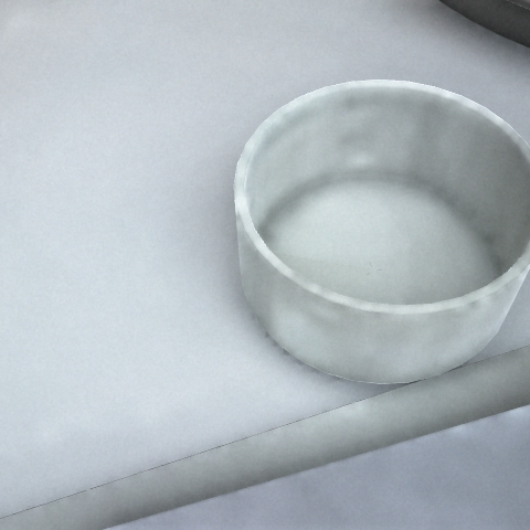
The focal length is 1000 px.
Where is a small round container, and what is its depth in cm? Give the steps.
Location: (434, 260)
Endpoints: (391, 80), (391, 383)
Span in the image = 383 - 80 = 303 px
Physical span ≈ 9.3 cm
Depth = focal length * physical span / span in the image = 1000 * 9.3 / 303 = 30.7 cm
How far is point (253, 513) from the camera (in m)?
0.251
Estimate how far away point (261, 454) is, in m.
0.279
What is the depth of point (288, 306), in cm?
27.7
